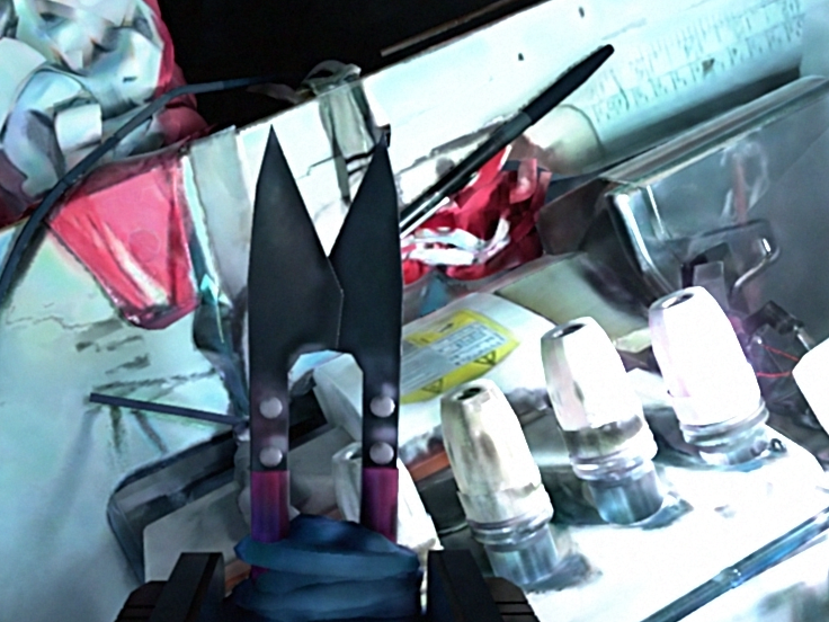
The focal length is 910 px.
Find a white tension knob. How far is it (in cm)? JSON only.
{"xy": [704, 380], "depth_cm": 22.8}
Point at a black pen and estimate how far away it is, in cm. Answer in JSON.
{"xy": [422, 212], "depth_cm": 39.3}
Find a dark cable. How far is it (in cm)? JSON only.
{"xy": [212, 86], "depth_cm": 43.2}
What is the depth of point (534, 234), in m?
0.421
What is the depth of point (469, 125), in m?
0.398
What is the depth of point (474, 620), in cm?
12.3
